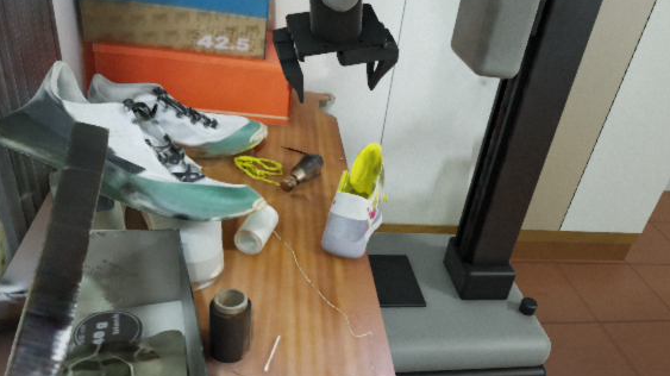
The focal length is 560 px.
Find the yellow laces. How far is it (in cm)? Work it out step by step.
Position in the image: (256, 174)
Edges: (233, 159), (281, 175)
Size in pixels = sqrt((281 - 233)^2 + (175 - 159)^2) = 51 px
True size ≈ 9.5 cm
Distance from the camera = focal length * true size / size in pixels = 560 * 9.5 / 51 = 104.3 cm
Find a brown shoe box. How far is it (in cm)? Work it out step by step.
Position in the image: (169, 29)
Edges: (169, 49), (174, 8)
Size in pixels = sqrt((174 - 169)^2 + (49 - 8)^2) = 41 px
True size ≈ 7.6 cm
Distance from the camera = focal length * true size / size in pixels = 560 * 7.6 / 41 = 103.8 cm
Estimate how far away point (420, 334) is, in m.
1.22
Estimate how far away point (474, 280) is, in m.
1.31
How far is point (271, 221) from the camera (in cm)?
82.2
